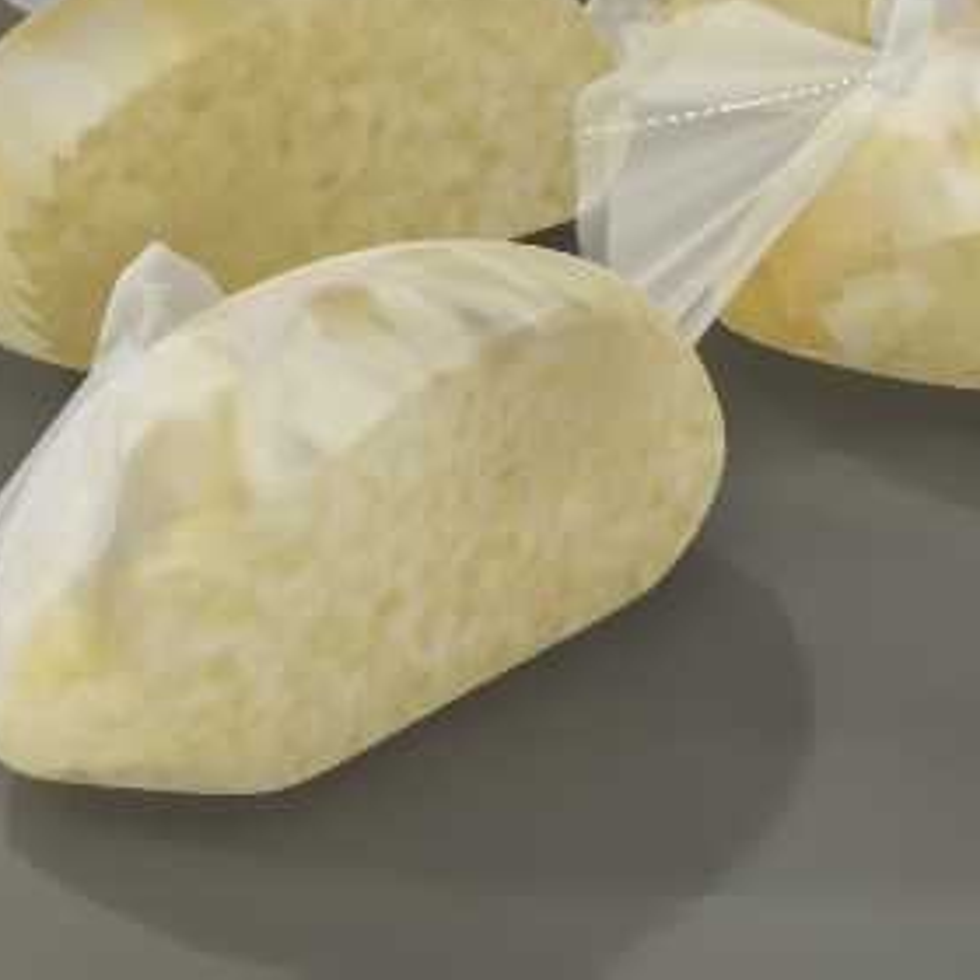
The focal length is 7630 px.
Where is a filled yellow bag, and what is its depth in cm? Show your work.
Position in the image: (502, 453)
Endpoints: (174, 252), (254, 794)
Size in the image = √((254 − 174)² + (794 − 252)²) = 548 px
Real size ≈ 8.1 cm
Depth = focal length × real size ÷ size in the image = 7630 × 8.1 ÷ 548 = 112.8 cm
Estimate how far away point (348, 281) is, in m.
1.15
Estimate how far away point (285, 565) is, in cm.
111.7
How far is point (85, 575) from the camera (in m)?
1.12
